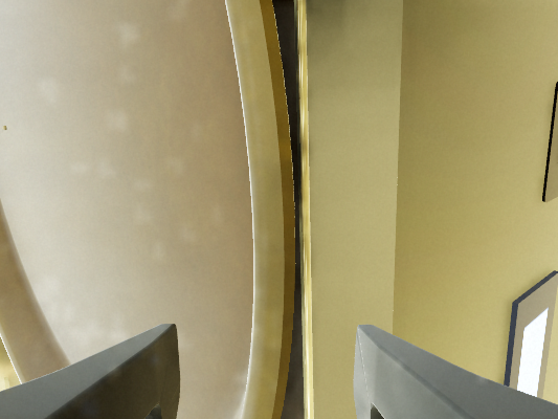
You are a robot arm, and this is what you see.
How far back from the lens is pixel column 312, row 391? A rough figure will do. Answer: It's 13 cm away.
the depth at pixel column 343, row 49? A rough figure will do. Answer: Depth: 12 cm.
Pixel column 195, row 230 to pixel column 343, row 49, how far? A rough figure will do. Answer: 7 cm
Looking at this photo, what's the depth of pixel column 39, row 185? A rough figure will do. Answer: Around 26 cm.
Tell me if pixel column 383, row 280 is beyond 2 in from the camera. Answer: yes
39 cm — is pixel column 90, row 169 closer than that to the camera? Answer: yes
